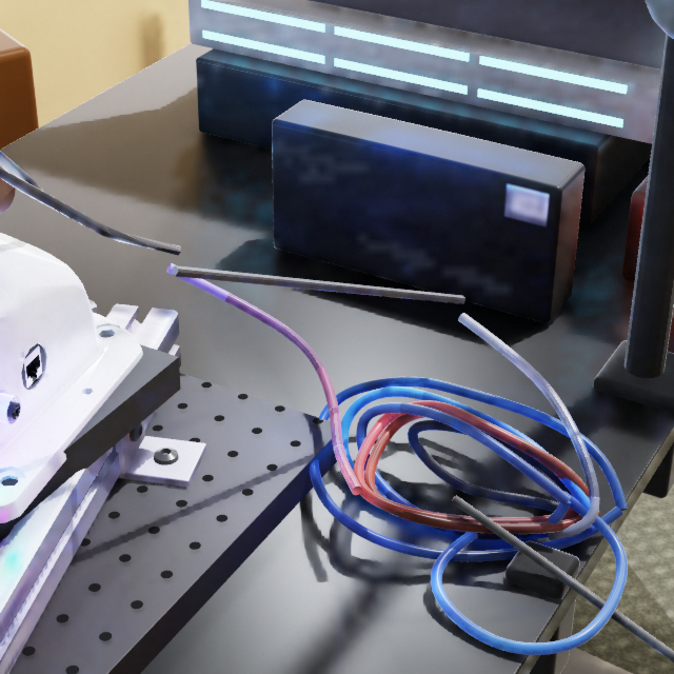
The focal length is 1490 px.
Along the viewing direction, how far away is the small computer near x=457, y=198? Roughly is fine. Reply in plain English.
Answer:
Somewhere near 38 in.
Along the viewing direction, how far away is the surface at x=379, y=126? Roughly is fine. Reply in plain English.
Answer:
Somewhere near 40 in.
Along the viewing direction, how far away is the surface at x=234, y=408? Roughly is fine. Reply in plain English.
Answer:
Somewhere near 34 in.
Along the viewing direction, how far away is the surface at x=26, y=272? Roughly is fine. Reply in plain English.
Answer:
Somewhere near 29 in.
Along the viewing direction, how far away is the surface at x=448, y=566? Roughly is fine. Reply in plain English.
Answer:
Somewhere near 31 in.
